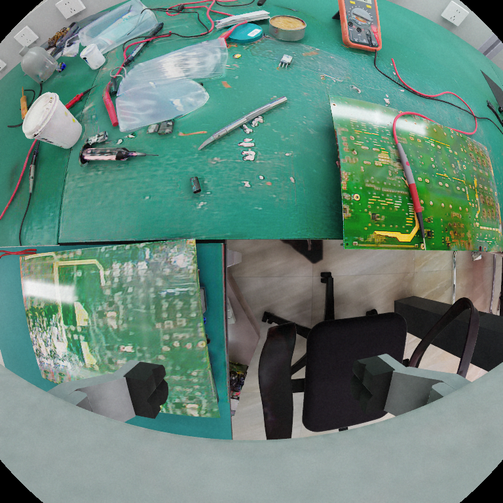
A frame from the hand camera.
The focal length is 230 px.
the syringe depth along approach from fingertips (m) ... 0.156
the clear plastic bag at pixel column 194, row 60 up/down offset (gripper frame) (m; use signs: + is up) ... +0.357
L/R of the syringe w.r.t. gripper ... left
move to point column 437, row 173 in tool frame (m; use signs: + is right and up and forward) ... +0.246, +0.161, +0.140
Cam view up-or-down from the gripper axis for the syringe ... up
